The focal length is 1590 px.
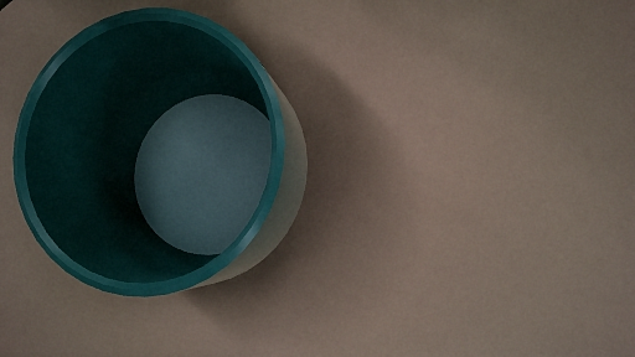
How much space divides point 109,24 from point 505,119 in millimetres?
96

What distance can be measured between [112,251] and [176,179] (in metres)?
0.028

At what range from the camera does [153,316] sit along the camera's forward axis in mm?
395

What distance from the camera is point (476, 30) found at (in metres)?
0.382

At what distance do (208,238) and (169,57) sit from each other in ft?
0.150

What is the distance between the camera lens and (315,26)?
393 mm

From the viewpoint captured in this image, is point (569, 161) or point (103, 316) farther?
point (103, 316)

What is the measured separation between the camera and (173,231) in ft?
1.286

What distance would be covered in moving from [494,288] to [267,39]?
85 mm

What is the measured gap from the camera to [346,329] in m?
0.381

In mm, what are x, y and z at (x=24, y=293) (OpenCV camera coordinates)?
(-75, 29, 405)

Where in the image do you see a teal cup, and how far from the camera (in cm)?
[138, 94], 39.0 cm

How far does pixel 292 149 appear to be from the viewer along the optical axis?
0.353 metres

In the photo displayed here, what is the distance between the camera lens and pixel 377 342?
0.378 metres

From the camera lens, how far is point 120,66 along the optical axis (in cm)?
37.6

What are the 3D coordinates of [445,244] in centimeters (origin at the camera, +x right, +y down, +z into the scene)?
(3.0, 1.6, 37.7)

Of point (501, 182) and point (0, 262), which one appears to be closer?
point (501, 182)
